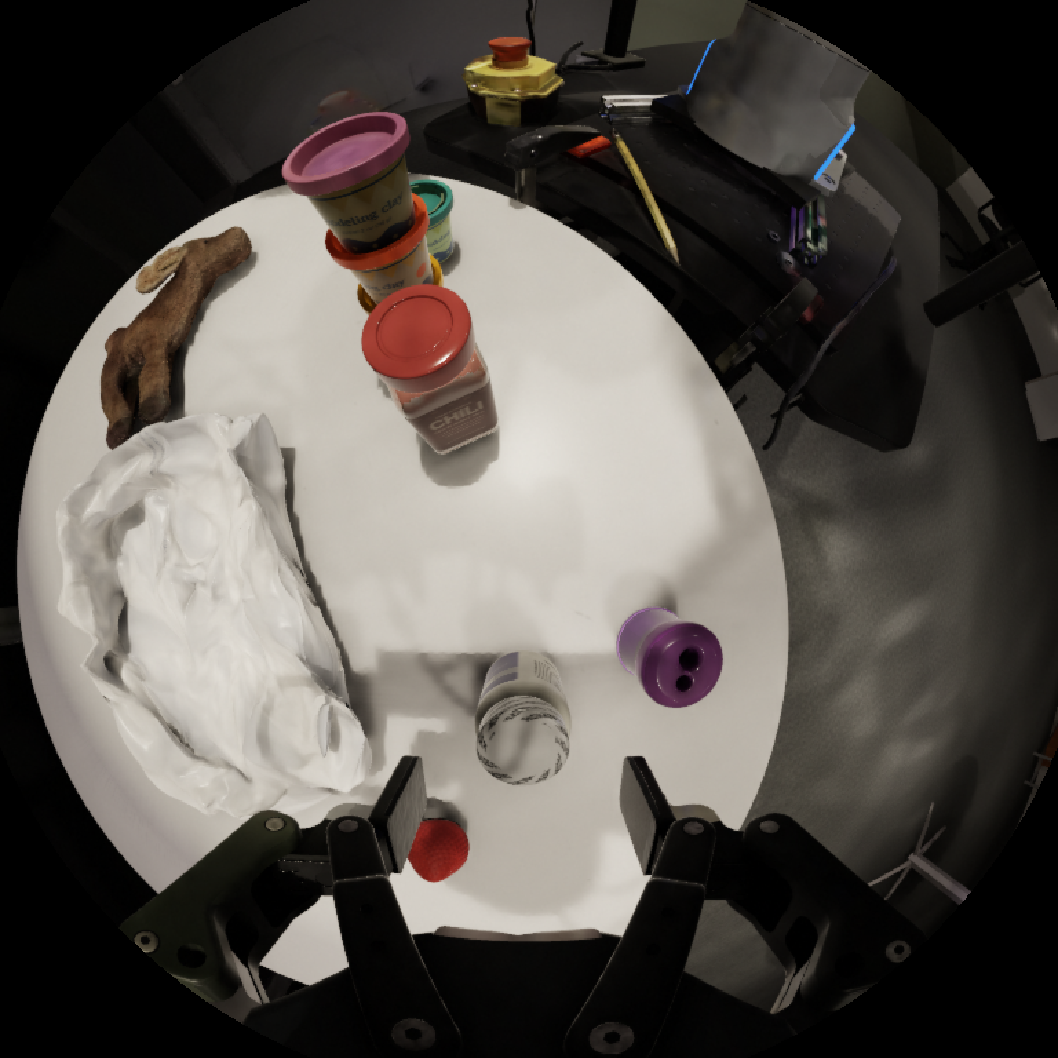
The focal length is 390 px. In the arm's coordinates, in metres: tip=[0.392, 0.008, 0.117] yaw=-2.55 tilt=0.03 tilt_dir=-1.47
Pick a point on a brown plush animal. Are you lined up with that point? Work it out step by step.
Brown plush animal: at (131, 372)
Spot straight below the gripper: (523, 734)
Offset right in the picture ≈ -0.365 m
Offset up in the picture ≈ 0.233 m
Picture right, in the arm's axes = (cos(yaw), sin(yaw)) = (cos(-2.55), sin(-2.55)) = (-0.830, -0.558)
Picture up, in the arm's axes = (-sin(yaw), cos(yaw)) = (0.558, -0.830)
Move = offset right * picture right + offset up * picture up = -0.365 * (-0.830, -0.558) + 0.233 * (0.558, -0.830) = (0.433, 0.010) m
Goal = tip + move = (0.392, 0.008) + (0.433, 0.010) = (0.825, 0.018) m
Length of the move = sqrt(0.433^2 + 0.010^2) = 0.433 m
Lined up (within 0.02 m)? 0.433 >= 0.02, so no
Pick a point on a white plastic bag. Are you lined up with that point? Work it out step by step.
White plastic bag: at (177, 553)
Spot straight below the gripper: (523, 734)
Offset right in the picture ≈ -0.277 m
Offset up in the picture ≈ 0.070 m
Picture right, in the arm's axes = (cos(yaw), sin(yaw)) = (cos(-2.55), sin(-2.55)) = (-0.830, -0.558)
Picture up, in the arm's axes = (-sin(yaw), cos(yaw)) = (0.558, -0.830)
Move = offset right * picture right + offset up * picture up = -0.277 * (-0.830, -0.558) + 0.070 * (0.558, -0.830) = (0.269, 0.096) m
Goal = tip + move = (0.392, 0.008) + (0.269, 0.096) = (0.661, 0.104) m
Length of the move = sqrt(0.269^2 + 0.096^2) = 0.286 m
Lined up (within 0.02 m)? 0.286 >= 0.02, so no
